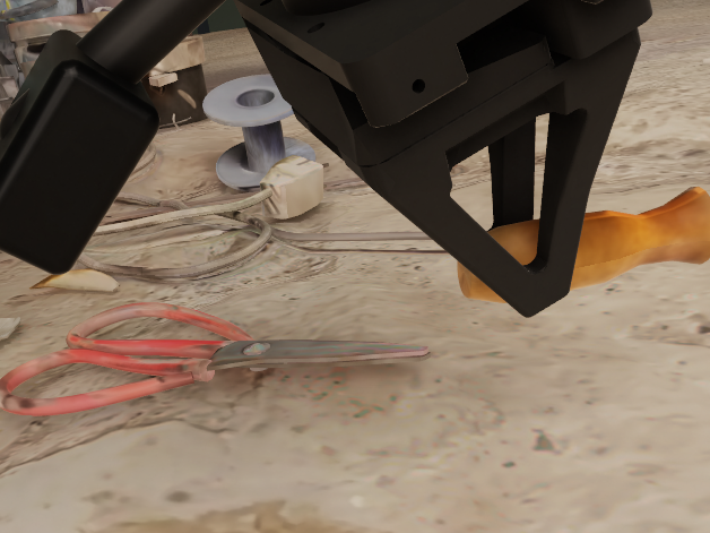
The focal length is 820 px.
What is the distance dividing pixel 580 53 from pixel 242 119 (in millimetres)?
495

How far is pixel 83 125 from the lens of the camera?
0.160 m

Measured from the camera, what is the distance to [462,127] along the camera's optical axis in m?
0.175

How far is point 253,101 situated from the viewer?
27.09 inches

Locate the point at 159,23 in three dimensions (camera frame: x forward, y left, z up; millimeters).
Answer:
(171, 40, 50)

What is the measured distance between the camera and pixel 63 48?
0.553ft

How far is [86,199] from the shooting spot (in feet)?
0.545

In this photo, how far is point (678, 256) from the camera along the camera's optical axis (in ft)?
0.818

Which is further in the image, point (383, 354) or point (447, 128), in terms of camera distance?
point (383, 354)

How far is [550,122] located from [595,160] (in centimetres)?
1.4

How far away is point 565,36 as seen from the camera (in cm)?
17.2

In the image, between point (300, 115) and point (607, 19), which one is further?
point (300, 115)

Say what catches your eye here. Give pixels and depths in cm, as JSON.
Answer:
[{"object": "red handled scissors", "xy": [85, 352], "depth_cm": 38.2}, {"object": "orange screwdriver", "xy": [637, 240], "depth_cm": 24.0}]

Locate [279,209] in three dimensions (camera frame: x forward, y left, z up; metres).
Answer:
(0.584, 0.054, 0.040)

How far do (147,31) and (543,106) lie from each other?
88mm

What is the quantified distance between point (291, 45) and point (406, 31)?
0.144 feet

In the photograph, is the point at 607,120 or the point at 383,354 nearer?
the point at 607,120

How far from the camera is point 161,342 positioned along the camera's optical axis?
1.245ft
